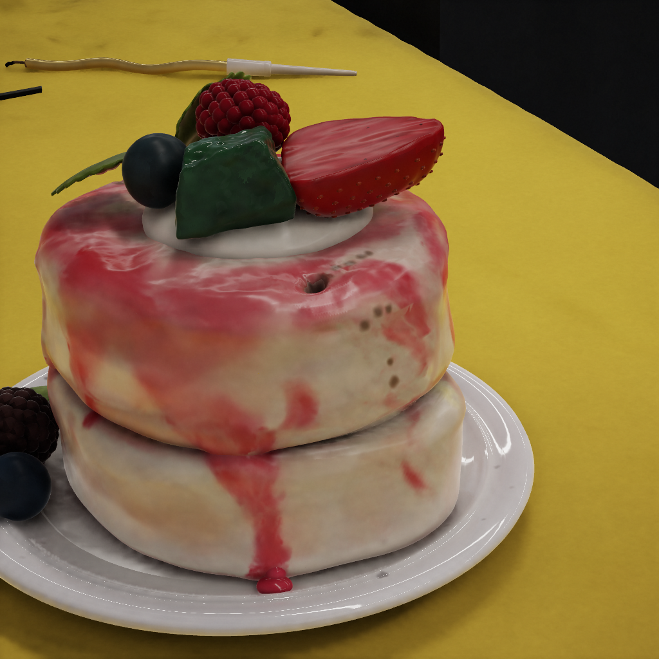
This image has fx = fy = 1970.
Q: depth from camera for the cake near <192, 370>
[m] Return JSON.
A: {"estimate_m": 0.367}
Q: Which is the more faraway one, the spot at <522, 181> or the spot at <243, 91>? Return JSON.
A: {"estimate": "spot at <522, 181>"}
Q: Let me know the depth of the spot at <508, 287>. [m] Return JSON.
A: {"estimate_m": 0.522}
